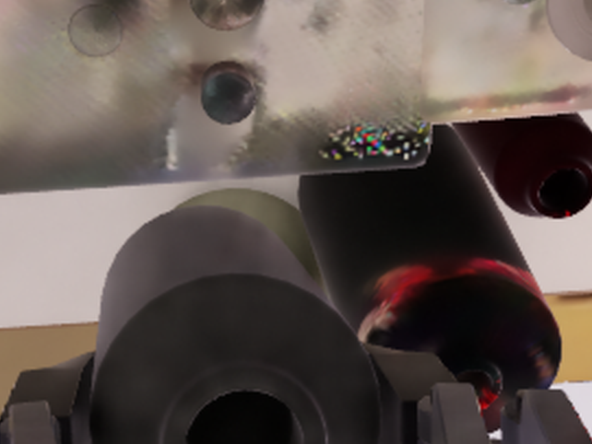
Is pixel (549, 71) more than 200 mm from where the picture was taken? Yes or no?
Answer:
yes
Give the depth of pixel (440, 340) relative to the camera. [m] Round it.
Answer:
roughly 0.45 m
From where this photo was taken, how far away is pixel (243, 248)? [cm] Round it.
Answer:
roughly 22 cm
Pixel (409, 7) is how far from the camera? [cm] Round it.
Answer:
roughly 33 cm
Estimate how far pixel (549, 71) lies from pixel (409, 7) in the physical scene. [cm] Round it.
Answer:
roughly 5 cm
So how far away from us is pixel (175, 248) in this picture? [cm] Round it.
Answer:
roughly 23 cm
